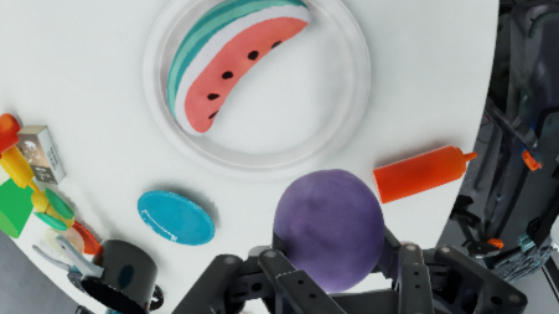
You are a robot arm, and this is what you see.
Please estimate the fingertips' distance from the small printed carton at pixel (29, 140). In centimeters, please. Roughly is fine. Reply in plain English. The small printed carton at pixel (29, 140) is 34 centimeters away.
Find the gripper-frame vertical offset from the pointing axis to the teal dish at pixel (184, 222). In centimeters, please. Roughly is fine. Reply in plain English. The up/down offset of the teal dish at pixel (184, 222) from the tool axis, in the gripper's own frame, is 5 centimeters down.
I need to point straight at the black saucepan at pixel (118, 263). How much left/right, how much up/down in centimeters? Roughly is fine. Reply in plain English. Approximately 25 centimeters left and 12 centimeters down.
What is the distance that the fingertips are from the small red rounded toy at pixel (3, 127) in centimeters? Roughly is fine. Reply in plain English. I estimate 38 centimeters.
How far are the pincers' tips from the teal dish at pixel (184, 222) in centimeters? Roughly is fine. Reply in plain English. 20 centimeters in a straight line.
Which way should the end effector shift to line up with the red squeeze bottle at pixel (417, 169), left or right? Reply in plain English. Right, that's it.
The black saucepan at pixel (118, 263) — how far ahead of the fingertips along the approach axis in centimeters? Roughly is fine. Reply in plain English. 11 centimeters from the fingertips.
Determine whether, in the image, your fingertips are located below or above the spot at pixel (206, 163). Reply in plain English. The fingertips appear below the spot at pixel (206, 163) in the image.
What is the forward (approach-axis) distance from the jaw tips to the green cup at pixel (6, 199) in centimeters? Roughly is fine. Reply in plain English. The green cup at pixel (6, 199): 5 centimeters.
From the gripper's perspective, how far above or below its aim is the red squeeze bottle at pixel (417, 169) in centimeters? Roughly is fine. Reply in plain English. Target offset 3 centimeters up.
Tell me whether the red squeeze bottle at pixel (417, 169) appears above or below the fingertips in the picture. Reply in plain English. The red squeeze bottle at pixel (417, 169) appears above the fingertips in the picture.
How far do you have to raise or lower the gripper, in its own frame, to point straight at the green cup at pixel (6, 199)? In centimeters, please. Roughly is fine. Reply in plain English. The up/down move of the end effector in its own frame that lines it up with the green cup at pixel (6, 199) is 1 centimeter down.
